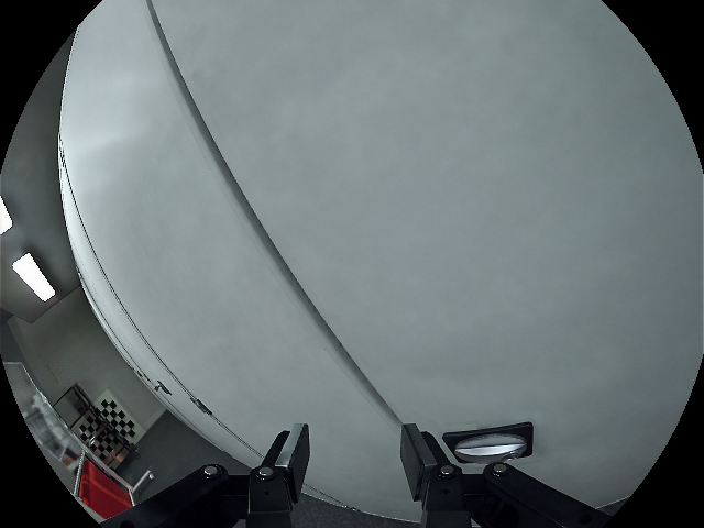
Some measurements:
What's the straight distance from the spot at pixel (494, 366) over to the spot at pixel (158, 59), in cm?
33.4cm
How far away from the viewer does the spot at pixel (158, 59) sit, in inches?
4.2in
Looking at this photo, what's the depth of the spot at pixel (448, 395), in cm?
15.9cm
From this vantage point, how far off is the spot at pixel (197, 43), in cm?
9.6cm
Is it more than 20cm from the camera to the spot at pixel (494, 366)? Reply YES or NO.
NO
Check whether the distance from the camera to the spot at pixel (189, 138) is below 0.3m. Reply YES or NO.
YES
